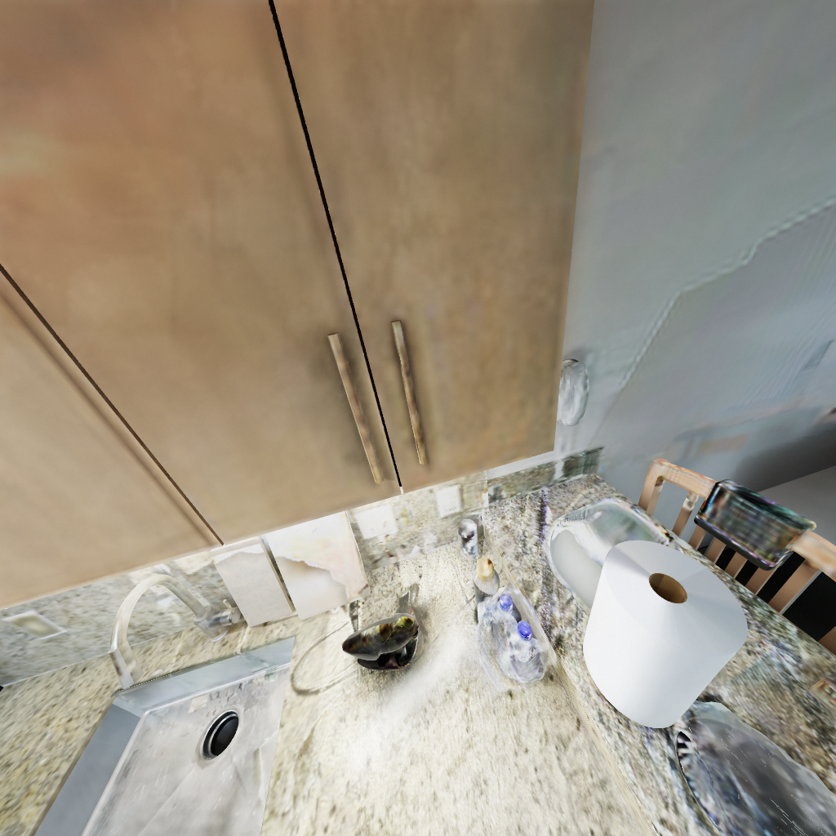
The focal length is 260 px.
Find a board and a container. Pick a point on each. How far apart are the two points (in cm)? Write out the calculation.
Board: pixel (253, 583), depth ≈ 78.2 cm
Container: pixel (485, 583), depth ≈ 63.7 cm
Offset in the image plane ≈ 66.5 cm
Depth offset = 78.2 − 63.7 = 14.5 cm
Straight-line distance = √(offset in the image plane² + depth offset²) = √(66.5² + 14.5²) = 68.1 cm
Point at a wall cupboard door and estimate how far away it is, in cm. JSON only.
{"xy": [456, 186], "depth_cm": 25.6}
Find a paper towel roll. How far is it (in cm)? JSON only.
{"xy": [653, 611], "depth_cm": 37.2}
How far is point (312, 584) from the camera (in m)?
0.792
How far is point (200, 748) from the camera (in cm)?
72.4
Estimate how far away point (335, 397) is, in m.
0.321
